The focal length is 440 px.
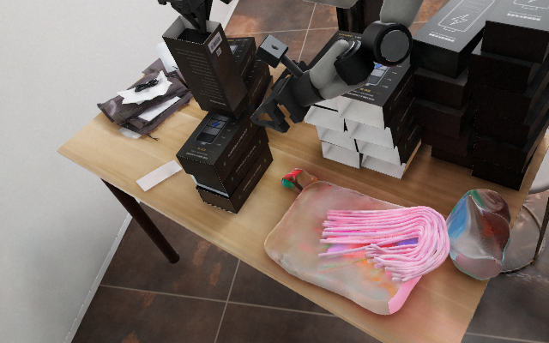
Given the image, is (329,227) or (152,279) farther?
(152,279)

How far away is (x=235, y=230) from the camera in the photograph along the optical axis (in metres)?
1.00

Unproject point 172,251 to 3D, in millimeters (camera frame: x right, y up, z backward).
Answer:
(-422, -333, -1810)

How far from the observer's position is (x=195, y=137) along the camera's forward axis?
3.129 ft

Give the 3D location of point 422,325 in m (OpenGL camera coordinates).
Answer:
(0.266, -0.276, -0.782)

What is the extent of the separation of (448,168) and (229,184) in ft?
1.62

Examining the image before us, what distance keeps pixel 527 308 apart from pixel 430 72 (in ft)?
3.38

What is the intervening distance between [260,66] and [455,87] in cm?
54.2

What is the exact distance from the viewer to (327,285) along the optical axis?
842 millimetres

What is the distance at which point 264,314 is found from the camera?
5.320 feet

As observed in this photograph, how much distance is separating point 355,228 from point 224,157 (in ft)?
1.01

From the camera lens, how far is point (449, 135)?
883 mm

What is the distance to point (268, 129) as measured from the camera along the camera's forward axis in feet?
3.91

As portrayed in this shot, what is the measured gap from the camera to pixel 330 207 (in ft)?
3.06

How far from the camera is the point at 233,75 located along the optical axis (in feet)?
2.89

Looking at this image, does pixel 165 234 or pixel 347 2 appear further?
pixel 165 234

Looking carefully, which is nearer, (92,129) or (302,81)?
(302,81)
